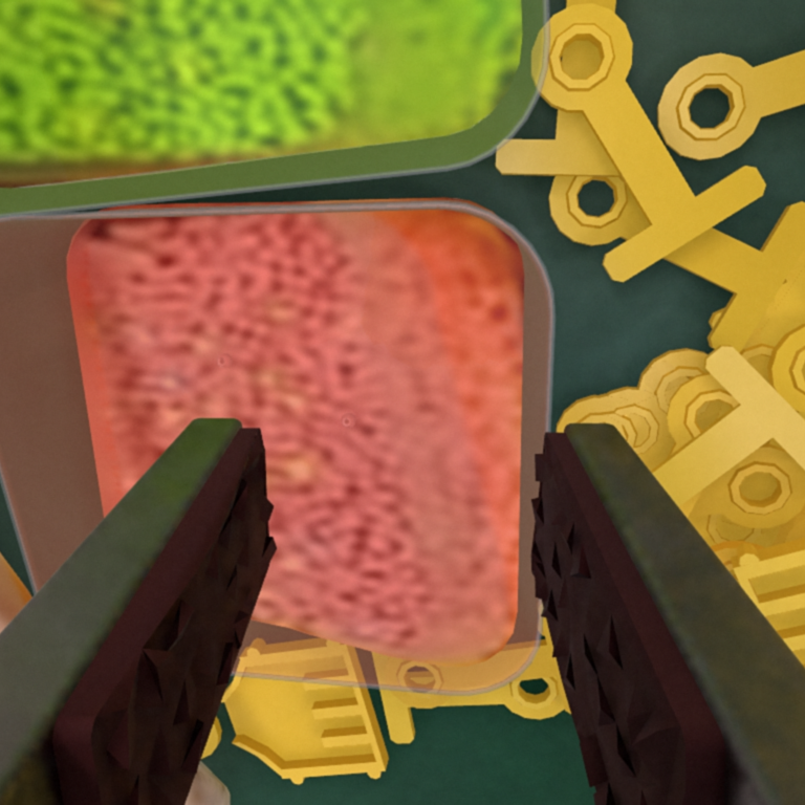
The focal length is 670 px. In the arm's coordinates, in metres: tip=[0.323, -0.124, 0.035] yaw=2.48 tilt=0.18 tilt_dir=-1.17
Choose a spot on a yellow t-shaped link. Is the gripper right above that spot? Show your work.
Yellow t-shaped link: pixel (791, 238)
Spot straight below the gripper: (468, 347)
Gap right in the picture ≈ 0.067 m
Gap up in the picture ≈ 0.026 m
Picture right, in the arm's axes = (cos(yaw), sin(yaw)) = (cos(2.48), sin(2.48)) = (-0.789, 0.614)
Picture up, in the arm's axes = (-sin(yaw), cos(yaw)) = (-0.614, -0.789)
Move = gap right × picture right + gap up × picture up = 0.067 × (-0.789, 0.614) + 0.026 × (-0.614, -0.789) = (-0.069, 0.021) m
Target = tip + move = (0.323, -0.124) + (-0.069, 0.021) = (0.254, -0.103) m
Length of the move = √((-0.069)² + 0.021²) = 0.072 m
Lined up (within 0.02 m)? 0.072 ≥ 0.02, so no
